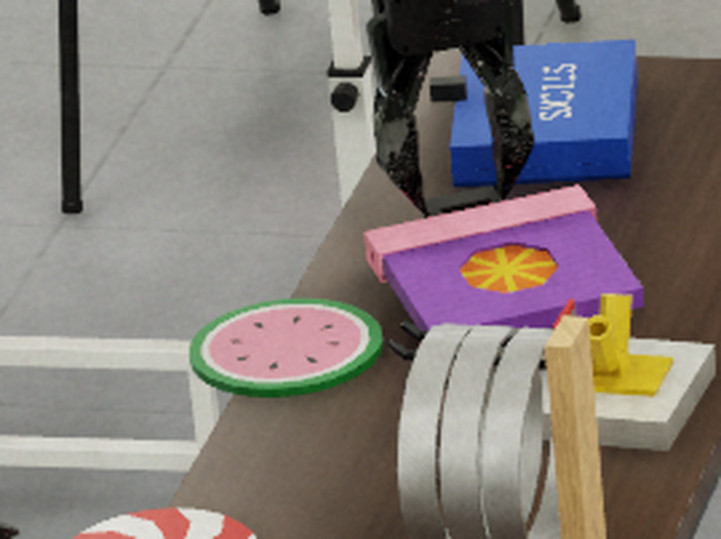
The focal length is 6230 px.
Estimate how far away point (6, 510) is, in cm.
598.8
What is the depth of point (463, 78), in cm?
448.6
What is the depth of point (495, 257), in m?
4.26
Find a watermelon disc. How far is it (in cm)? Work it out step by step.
Position in the image: (337, 340)
Endpoints: (189, 348), (381, 348)
Size in the image = 381 - 189 = 192 px
Physical size ~ 13.2 cm
Distance from the camera = focal length * physical size / size in the image = 6230 * 13.2 / 192 = 428.3 cm
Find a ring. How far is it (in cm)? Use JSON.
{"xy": [506, 486], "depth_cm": 378.2}
